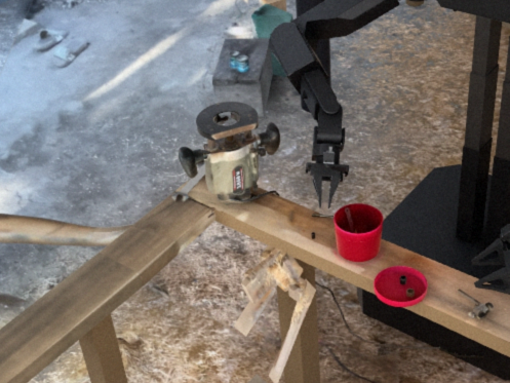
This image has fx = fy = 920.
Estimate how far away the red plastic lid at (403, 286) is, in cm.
206.1
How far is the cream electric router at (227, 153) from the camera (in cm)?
239.4
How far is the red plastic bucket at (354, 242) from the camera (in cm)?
226.8
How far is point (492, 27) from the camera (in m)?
2.375
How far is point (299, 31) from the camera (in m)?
2.351
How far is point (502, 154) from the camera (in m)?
2.562
